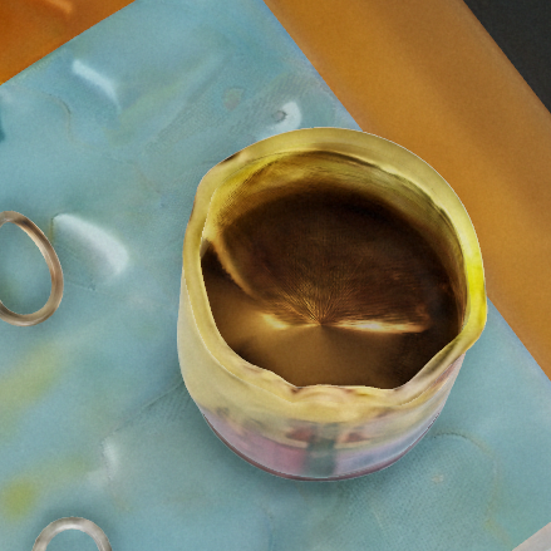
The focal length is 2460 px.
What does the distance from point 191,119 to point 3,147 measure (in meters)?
0.048

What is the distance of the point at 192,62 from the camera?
0.628m

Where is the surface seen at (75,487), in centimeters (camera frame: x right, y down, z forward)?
(-4.8, 5.1, 59.3)

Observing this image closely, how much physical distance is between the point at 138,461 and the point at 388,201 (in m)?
0.089

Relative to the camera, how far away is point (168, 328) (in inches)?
23.85

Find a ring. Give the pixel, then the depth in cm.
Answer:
(75,525), 58.7 cm

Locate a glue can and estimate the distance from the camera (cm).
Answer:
(384, 261), 57.9 cm

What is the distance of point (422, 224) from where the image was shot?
1.864 feet

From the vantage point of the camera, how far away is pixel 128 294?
1.995ft

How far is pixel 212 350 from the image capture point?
1.737 ft

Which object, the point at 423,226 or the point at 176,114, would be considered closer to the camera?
the point at 423,226

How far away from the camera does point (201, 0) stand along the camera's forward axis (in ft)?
2.077

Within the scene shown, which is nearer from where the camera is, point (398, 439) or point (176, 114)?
point (398, 439)

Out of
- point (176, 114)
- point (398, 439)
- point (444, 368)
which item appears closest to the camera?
point (444, 368)

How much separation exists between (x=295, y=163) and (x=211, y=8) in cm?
8.9

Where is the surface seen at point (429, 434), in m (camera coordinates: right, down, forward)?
(0.038, 0.039, 0.600)

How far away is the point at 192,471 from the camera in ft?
1.952

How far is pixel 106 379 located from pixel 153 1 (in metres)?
0.101

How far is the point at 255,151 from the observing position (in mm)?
543
